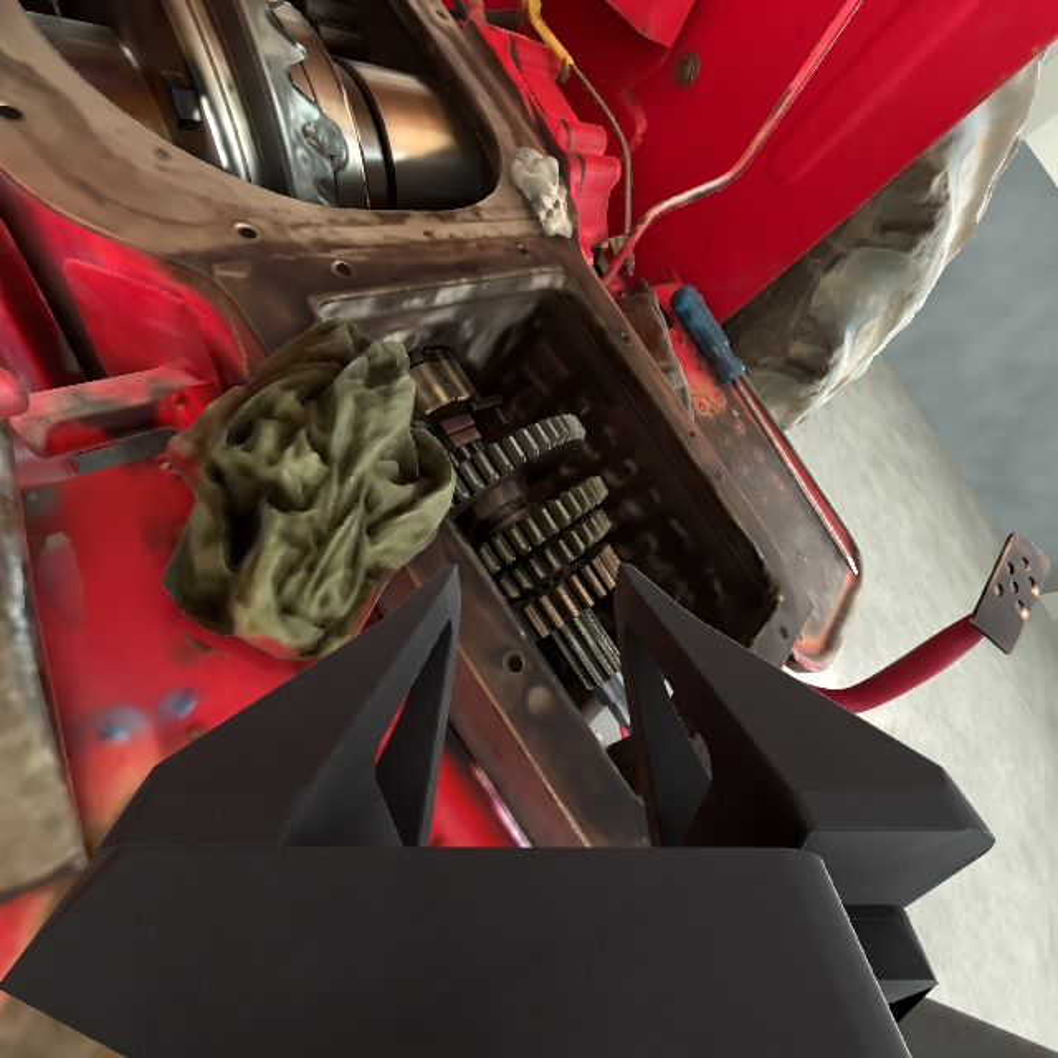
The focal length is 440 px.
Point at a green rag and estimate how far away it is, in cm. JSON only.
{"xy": [305, 435], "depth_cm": 17.9}
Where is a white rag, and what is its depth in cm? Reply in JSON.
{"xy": [533, 164], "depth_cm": 34.3}
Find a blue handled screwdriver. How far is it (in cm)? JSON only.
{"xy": [698, 316], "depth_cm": 51.1}
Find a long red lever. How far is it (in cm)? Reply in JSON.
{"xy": [792, 88], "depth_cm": 35.0}
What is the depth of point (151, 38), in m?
0.249
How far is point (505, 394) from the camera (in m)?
0.481
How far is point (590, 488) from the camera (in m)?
0.325
